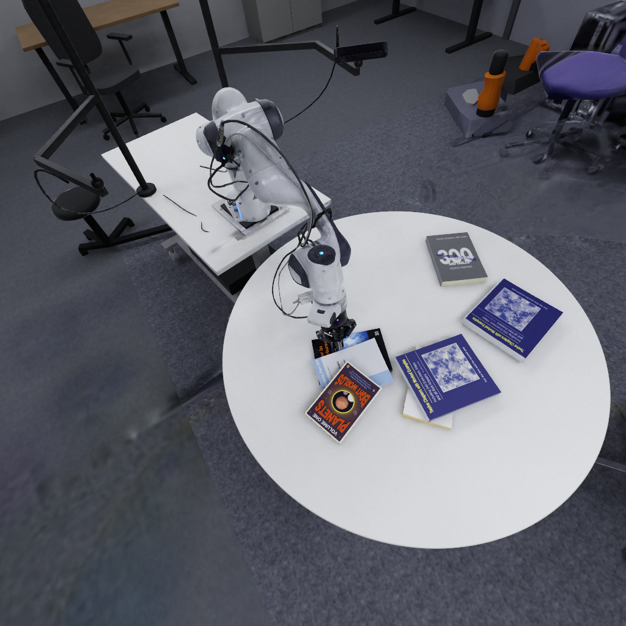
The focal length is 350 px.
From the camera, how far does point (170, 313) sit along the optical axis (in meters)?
2.214

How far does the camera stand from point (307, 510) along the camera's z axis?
153.2 centimetres

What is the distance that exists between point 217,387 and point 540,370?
1495 millimetres

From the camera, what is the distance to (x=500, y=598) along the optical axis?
1.311 meters

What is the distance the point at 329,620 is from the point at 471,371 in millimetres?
1115

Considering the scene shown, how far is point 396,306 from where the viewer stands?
3.981 ft

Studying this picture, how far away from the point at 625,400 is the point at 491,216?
1351mm

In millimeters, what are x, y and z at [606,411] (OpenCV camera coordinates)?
(805, 271, 956)

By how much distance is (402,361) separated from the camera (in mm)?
1040

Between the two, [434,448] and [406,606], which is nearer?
[434,448]

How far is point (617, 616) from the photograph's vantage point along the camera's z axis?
1255mm

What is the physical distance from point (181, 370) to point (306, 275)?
54.16 inches

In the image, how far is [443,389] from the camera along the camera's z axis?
0.989m

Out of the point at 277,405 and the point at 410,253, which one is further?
the point at 410,253

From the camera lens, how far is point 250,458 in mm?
1678

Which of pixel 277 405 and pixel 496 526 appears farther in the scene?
pixel 277 405

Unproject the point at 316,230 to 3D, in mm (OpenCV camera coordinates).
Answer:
(17, -349, 1469)
